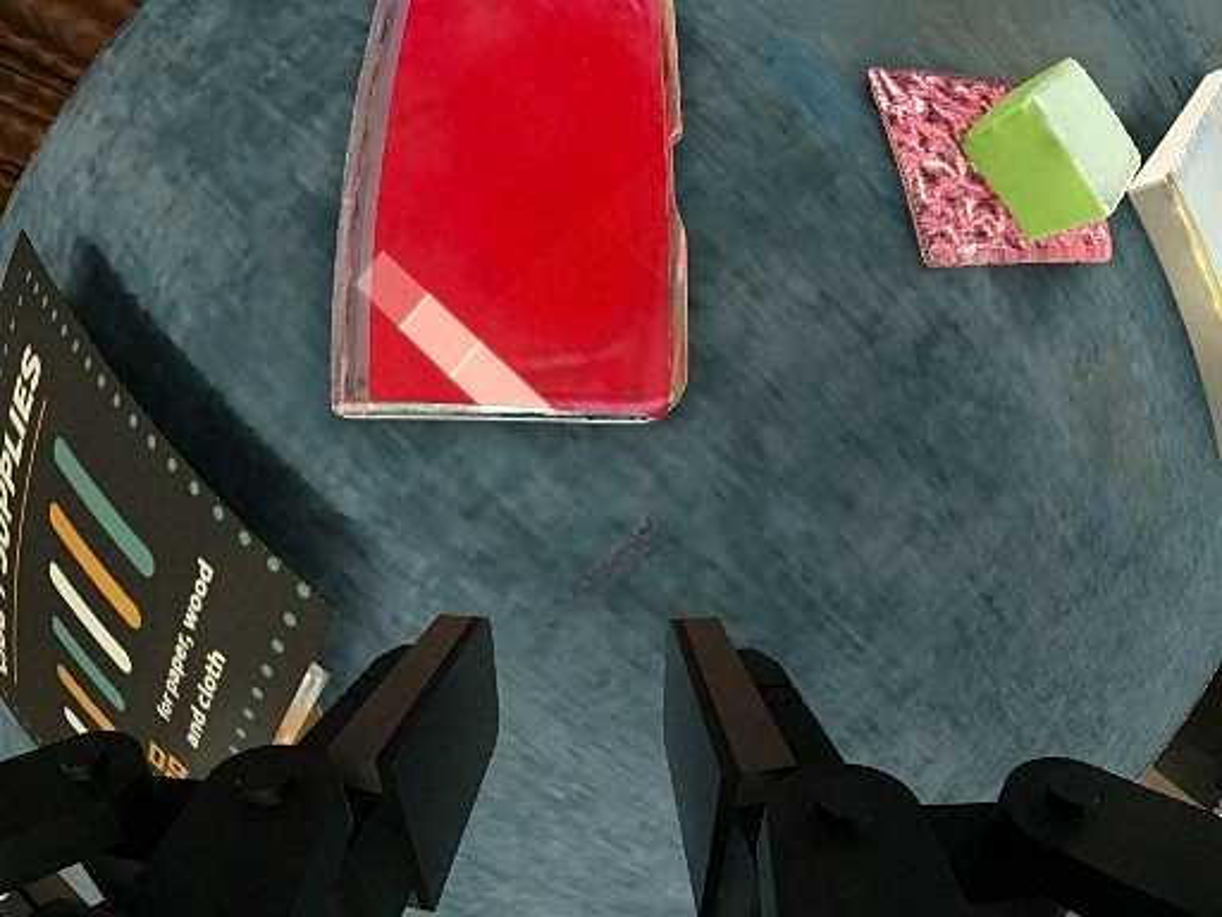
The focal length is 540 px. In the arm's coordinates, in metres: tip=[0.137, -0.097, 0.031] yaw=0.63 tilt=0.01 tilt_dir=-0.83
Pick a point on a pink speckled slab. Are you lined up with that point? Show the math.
Pink speckled slab: at (905, 101)
Where the gripper would land: (591, 564)
Gap right in the image: about 0.087 m
Gap up in the image: about 0.127 m
Image right, in the arm's axes = (cos(yaw), sin(yaw)) = (cos(0.63), sin(0.63)) = (0.808, 0.589)
Image up, in the arm's axes = (-sin(yaw), cos(yaw)) = (-0.589, 0.808)
Move = gap right * image right + gap up * image up = 0.087 * (0.808, 0.589) + 0.127 * (-0.589, 0.808) = (-0.005, 0.154) m
Goal = tip + move = (0.137, -0.097) + (-0.005, 0.154) = (0.132, 0.057) m
Length of the move = sqrt((-0.005)^2 + 0.154^2) = 0.154 m
Lined up (within 0.02 m)? 0.154 >= 0.02, so no
